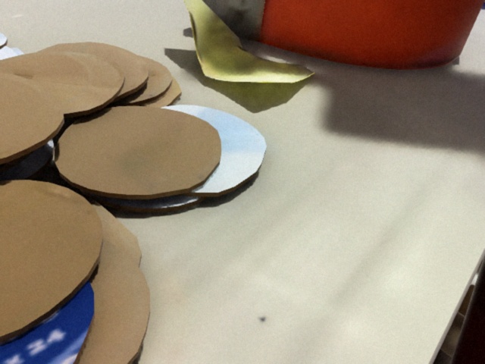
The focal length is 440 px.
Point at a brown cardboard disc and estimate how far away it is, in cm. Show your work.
Location: (121, 134)
Endpoints: (54, 152), (221, 152)
Size in the image = 221 - 54 = 167 px
True size ≈ 5.6 cm
Depth = focal length × true size / size in the image = 440 × 5.6 / 167 = 14.8 cm
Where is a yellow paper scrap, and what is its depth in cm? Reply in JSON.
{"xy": [208, 35], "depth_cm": 22.4}
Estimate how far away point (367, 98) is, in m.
0.22
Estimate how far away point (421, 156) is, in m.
0.18
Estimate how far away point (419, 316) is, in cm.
12.1
